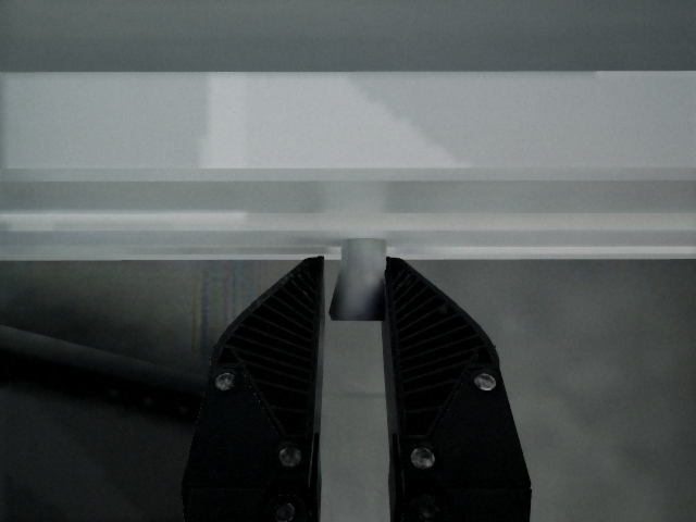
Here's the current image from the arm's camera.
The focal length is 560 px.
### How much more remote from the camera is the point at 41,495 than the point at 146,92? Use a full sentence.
Along the optical axis, the point at 41,495 lies beyond the point at 146,92 by 46.8 cm.

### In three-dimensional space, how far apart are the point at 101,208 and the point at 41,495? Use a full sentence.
Between the point at 101,208 and the point at 41,495, the distance is 56.5 cm.

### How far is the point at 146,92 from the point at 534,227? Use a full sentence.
Between the point at 146,92 and the point at 534,227, the distance is 9.3 cm.

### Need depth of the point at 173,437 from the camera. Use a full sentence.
Seen from the camera, the point at 173,437 lies at a depth of 55.2 cm.

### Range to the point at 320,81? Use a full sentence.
From the lens, the point at 320,81 is about 8.0 cm away.

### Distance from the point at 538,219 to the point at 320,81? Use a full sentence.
The Euclidean distance from the point at 320,81 to the point at 538,219 measures 7.3 cm.

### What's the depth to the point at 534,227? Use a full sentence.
The depth of the point at 534,227 is 13.5 cm.

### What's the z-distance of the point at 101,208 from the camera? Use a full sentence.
The distance from the camera to the point at 101,208 comes out to 10.3 cm.

